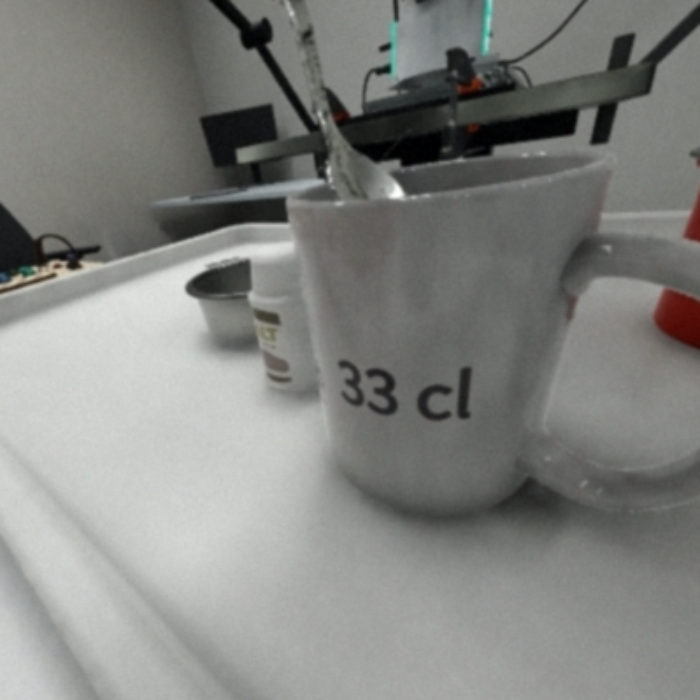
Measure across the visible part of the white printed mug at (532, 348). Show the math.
Actual size ≈ 10.1 cm
Edge pixels: (524, 152), (538, 480)
Apparent size = sqrt((538 - 524)^2 + (480 - 152)^2) = 328 px
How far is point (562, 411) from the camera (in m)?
0.149
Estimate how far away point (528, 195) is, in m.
0.064
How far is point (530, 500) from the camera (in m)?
0.116
